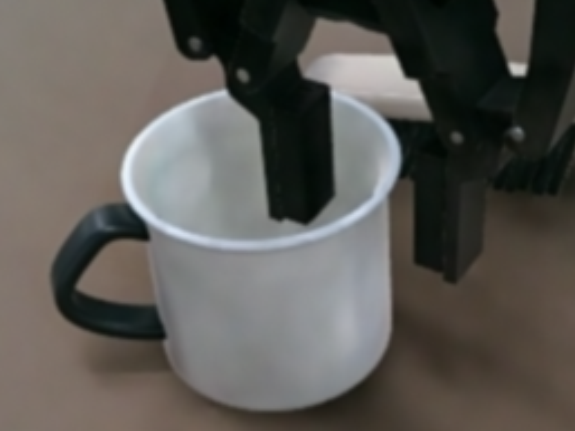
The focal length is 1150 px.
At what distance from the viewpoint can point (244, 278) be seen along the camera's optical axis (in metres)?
0.37

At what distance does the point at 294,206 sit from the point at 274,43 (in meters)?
0.06

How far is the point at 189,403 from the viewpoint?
0.42 meters

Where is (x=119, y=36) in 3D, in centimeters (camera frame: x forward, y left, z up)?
(64.2, 9.3, 9.9)

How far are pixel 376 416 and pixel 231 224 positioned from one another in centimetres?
10.2

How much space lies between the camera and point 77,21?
66.0cm

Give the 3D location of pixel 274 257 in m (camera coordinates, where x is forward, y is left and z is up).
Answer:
(0.367, 0.004, -0.014)

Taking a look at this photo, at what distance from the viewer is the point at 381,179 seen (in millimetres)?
386

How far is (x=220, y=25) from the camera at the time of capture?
0.36 meters

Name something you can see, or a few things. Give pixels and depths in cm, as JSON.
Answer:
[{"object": "white cup", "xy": [224, 329], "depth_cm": 38.8}]

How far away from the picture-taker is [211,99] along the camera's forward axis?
428 mm

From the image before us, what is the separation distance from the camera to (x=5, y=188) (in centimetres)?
53.5

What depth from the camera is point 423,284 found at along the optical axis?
1.518 ft

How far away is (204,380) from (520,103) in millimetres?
166
